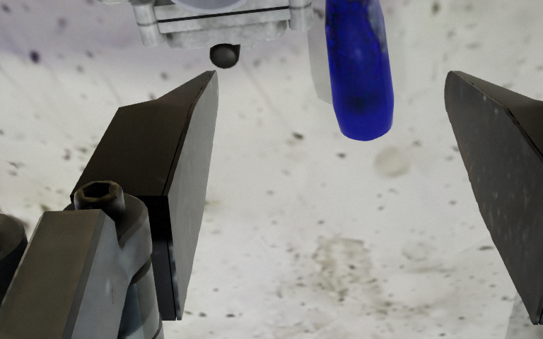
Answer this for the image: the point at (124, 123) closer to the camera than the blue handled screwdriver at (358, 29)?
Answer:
yes
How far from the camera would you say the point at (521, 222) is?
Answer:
approximately 89 mm
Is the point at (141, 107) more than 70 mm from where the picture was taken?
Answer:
yes
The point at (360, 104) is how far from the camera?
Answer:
approximately 262 mm
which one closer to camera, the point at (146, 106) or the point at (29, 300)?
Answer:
the point at (29, 300)
